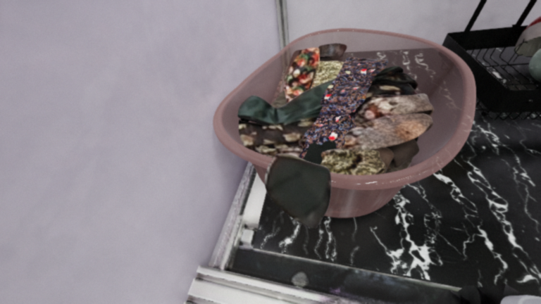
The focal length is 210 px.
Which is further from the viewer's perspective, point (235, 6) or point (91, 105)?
point (235, 6)

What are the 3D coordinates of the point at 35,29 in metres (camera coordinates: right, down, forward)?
(-0.150, -0.078, 0.132)

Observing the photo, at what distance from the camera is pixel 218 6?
13.25 inches

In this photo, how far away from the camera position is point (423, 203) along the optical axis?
1.143ft

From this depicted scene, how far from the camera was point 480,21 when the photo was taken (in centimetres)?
61.5

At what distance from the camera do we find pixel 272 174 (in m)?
0.230

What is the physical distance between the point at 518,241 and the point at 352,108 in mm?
299

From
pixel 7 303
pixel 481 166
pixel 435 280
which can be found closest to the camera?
pixel 7 303

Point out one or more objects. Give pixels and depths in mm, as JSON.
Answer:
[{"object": "translucent pink plastic tub", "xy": [457, 90], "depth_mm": 307}, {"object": "mottled brown tie", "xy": [388, 130], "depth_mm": 308}, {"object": "dark green tie", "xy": [301, 103], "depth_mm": 399}, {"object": "black dish rack", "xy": [531, 100], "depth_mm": 371}, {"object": "dark patterned tie", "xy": [333, 124], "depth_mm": 326}]

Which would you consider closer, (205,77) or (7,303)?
(7,303)

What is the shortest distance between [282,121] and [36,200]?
1.027 feet

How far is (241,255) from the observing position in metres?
0.345

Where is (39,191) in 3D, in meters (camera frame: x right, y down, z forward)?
(-0.156, 0.026, 0.139)

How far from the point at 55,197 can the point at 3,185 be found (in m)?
0.028

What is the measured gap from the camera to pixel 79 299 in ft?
0.553

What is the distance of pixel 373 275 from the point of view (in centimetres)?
30.0

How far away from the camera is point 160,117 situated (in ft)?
0.777

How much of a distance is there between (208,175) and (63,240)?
198 millimetres
